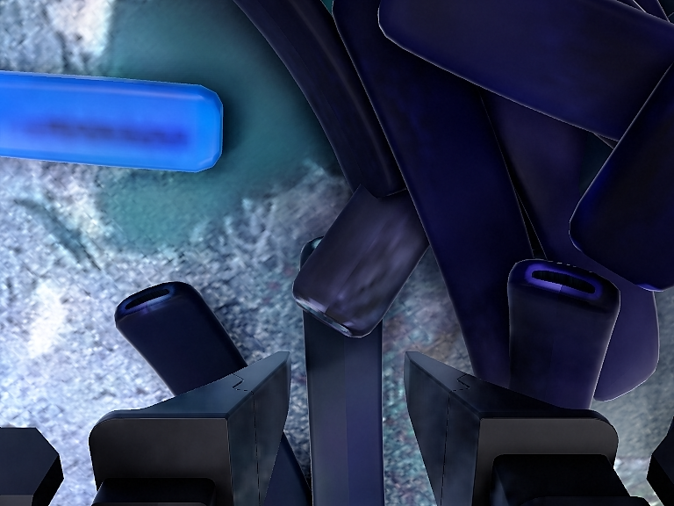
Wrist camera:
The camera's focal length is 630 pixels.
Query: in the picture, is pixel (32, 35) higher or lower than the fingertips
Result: higher
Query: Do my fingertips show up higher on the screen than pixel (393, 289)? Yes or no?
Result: no
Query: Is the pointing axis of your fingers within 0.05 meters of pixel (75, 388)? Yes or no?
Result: no
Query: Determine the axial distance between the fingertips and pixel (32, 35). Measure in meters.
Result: 0.006 meters
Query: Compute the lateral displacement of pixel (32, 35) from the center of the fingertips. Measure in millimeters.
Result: left by 87 millimeters
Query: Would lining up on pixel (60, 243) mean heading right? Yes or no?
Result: no
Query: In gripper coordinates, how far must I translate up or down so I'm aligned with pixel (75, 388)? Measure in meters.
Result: down by 0.014 meters
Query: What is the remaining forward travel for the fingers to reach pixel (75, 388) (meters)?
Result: 0.006 meters
